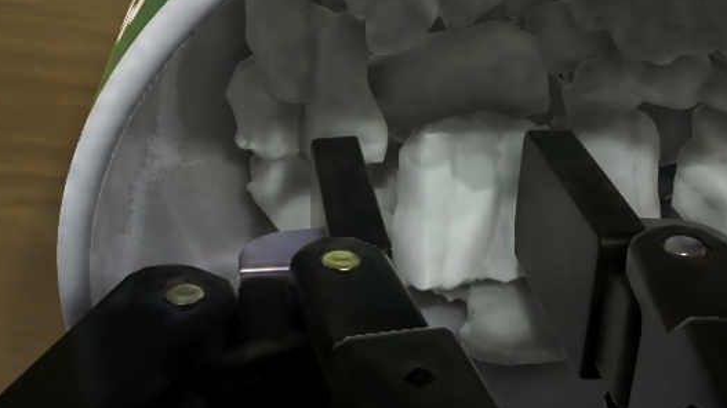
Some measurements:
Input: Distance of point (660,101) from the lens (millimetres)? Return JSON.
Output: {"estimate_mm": 181}
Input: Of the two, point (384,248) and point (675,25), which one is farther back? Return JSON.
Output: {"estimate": "point (675,25)"}
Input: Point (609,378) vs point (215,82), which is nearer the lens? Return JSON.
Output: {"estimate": "point (609,378)"}
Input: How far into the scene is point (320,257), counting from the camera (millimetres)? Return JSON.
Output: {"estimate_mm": 127}
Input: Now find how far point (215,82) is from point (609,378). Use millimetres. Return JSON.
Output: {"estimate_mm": 80}
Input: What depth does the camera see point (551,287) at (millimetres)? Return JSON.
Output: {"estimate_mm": 160}
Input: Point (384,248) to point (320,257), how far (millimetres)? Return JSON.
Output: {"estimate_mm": 12}
